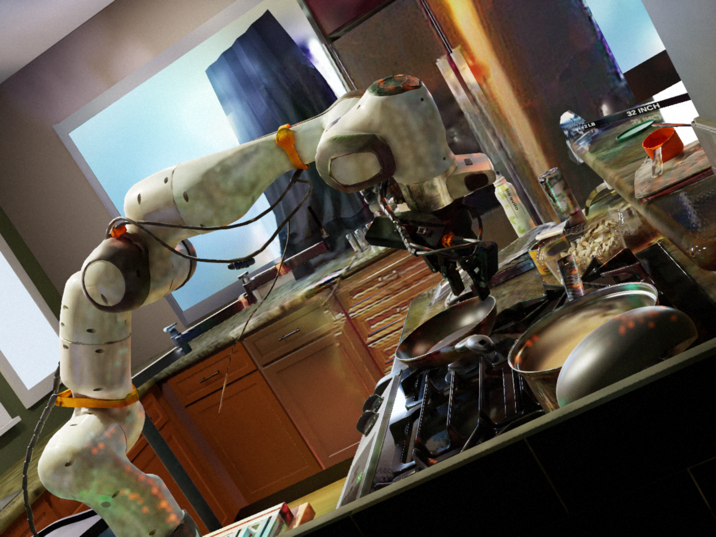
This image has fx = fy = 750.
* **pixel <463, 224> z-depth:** 1058 mm.
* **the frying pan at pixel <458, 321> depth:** 1401 mm.
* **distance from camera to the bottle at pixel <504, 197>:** 1930 mm.
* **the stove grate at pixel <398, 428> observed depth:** 1162 mm.
